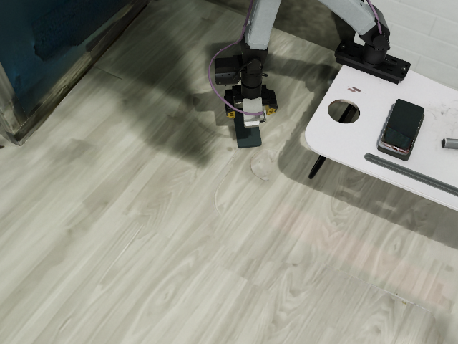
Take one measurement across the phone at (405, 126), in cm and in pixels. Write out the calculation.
Physical size: about 7.2 cm
Edge pixels: (387, 120), (416, 131)
Size in the image = sqrt((416 - 387)^2 + (131 - 120)^2) = 31 px
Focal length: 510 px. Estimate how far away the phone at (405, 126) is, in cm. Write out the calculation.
Distance = focal length * physical size / size in the image = 510 * 7.2 / 31 = 118.5 cm
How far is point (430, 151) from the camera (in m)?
1.246
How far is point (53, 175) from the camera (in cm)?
145.3
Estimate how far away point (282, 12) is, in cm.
190.8
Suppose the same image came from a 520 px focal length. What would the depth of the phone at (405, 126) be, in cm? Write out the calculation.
Distance = focal length * physical size / size in the image = 520 * 7.2 / 31 = 120.8 cm
